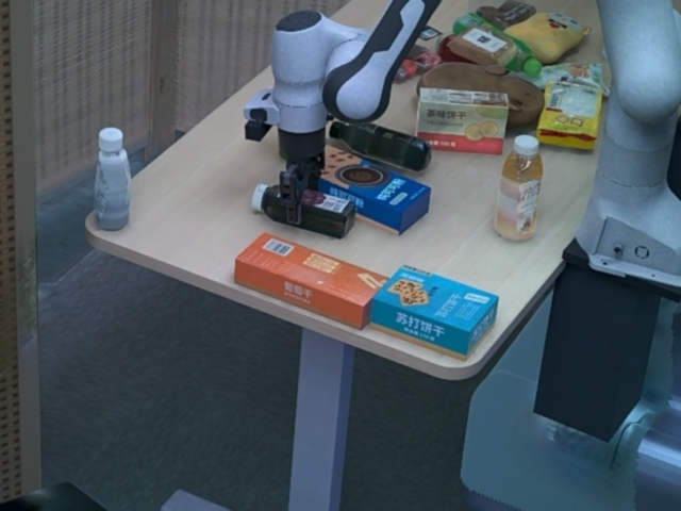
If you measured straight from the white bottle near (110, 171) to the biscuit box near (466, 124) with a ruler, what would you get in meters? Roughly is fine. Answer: around 0.7 m
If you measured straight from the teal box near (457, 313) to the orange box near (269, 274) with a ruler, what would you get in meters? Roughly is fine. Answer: around 0.3 m
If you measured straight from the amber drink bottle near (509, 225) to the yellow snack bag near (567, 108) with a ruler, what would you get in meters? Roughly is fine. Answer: around 0.4 m
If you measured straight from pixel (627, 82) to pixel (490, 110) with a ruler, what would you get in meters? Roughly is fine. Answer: around 0.5 m
